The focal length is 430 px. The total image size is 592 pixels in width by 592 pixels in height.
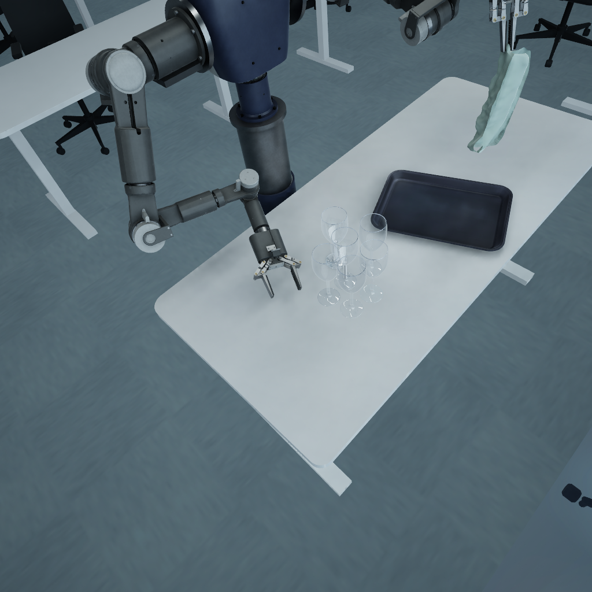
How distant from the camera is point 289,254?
1.394m

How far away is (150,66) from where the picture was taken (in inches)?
40.79

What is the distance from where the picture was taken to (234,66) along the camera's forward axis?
1.164 meters

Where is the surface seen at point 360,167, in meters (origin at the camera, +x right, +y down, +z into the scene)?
(0.239, -0.477, 1.610)

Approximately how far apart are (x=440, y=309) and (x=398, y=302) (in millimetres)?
115

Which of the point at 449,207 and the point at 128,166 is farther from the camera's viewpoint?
the point at 449,207

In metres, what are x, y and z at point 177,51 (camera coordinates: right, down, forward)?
(-0.288, -0.595, 1.058)

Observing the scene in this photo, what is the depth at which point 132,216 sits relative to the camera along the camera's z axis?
110.2 cm

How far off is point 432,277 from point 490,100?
1.599ft

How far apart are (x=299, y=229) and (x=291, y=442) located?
2.319ft

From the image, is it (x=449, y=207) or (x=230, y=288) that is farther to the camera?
(x=449, y=207)

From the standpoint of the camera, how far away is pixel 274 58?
1223 millimetres

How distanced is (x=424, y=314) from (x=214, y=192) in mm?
680

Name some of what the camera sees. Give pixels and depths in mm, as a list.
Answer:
- clear wine glass (355,273): 1163 mm
- black serving tray (483,227): 1370 mm
- green cloth (499,97): 1089 mm

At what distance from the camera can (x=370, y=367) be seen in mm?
1131

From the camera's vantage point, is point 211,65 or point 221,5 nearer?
point 221,5

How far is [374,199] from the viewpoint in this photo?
1500mm

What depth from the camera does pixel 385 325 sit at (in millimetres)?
1201
